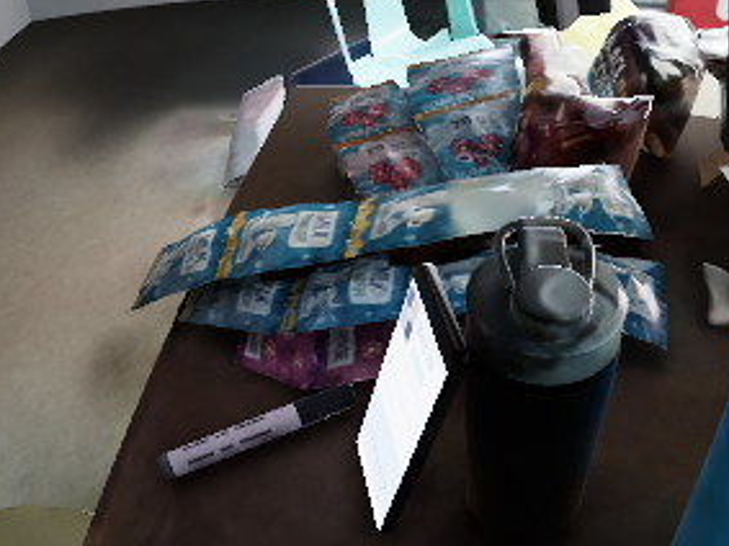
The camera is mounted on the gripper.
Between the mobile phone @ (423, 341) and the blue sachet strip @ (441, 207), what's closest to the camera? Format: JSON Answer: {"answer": "mobile phone"}
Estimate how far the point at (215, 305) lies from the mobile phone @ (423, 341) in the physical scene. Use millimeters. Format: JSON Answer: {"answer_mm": 231}
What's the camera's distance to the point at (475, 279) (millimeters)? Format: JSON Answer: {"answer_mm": 318}
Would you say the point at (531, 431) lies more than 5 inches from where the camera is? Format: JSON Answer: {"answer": true}
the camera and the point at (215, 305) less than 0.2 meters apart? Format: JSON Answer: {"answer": false}
